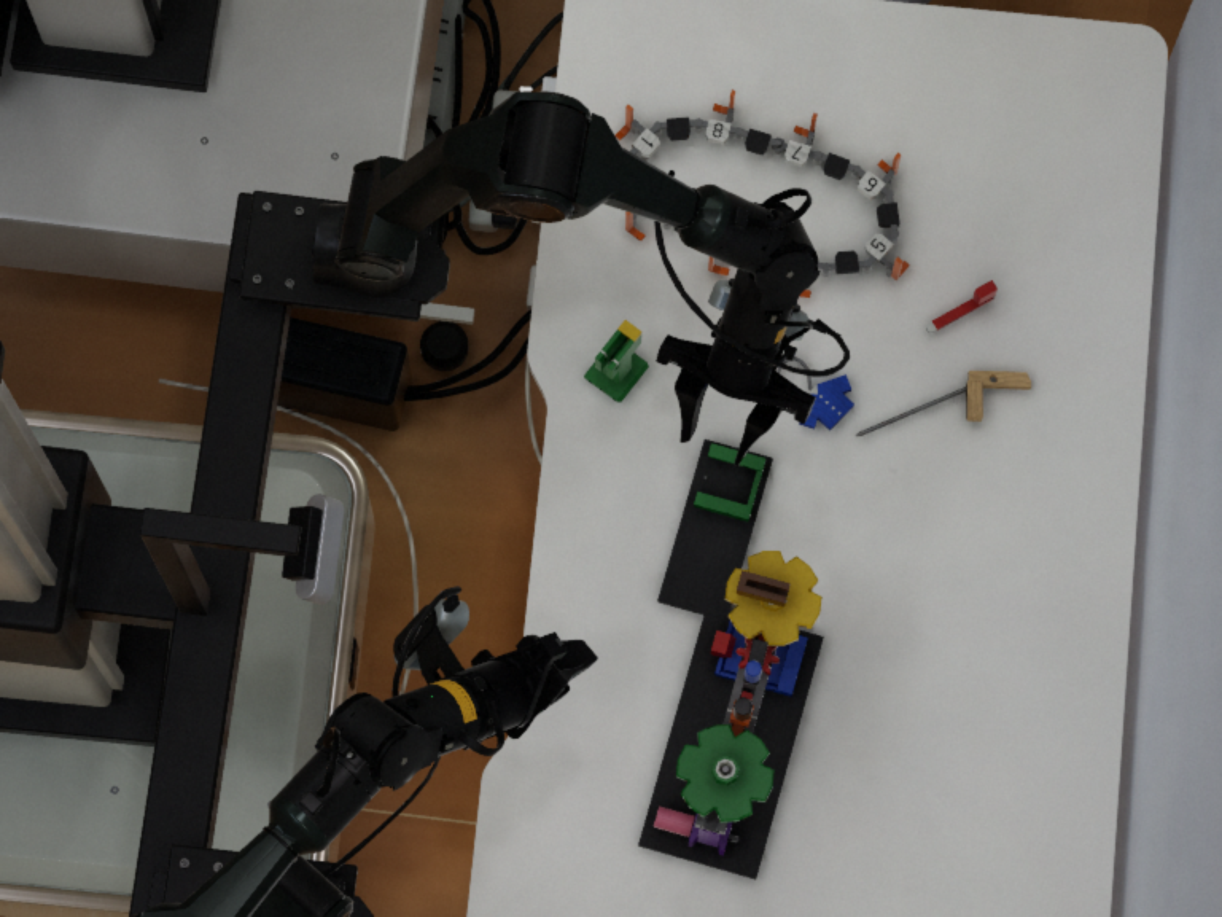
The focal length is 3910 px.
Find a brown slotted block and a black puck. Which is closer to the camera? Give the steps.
Brown slotted block: pixel (747, 585), depth ≈ 352.4 cm
Black puck: pixel (447, 354), depth ≈ 449.4 cm
Depths: 352.4 < 449.4
Closer: brown slotted block
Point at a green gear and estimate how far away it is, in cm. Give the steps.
Location: (708, 784)
Endpoints: (713, 725), (737, 821)
Span in pixels = √((737 − 713)² + (821 − 725)²) = 99 px
Physical span ≈ 8.8 cm
Distance = focal length × physical span / span in pixels = 3910 × 8.8 / 99 = 347.6 cm
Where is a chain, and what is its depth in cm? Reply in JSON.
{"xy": [796, 155], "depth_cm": 377.7}
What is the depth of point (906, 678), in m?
3.68
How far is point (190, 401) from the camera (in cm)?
450.5
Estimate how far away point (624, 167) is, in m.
3.25
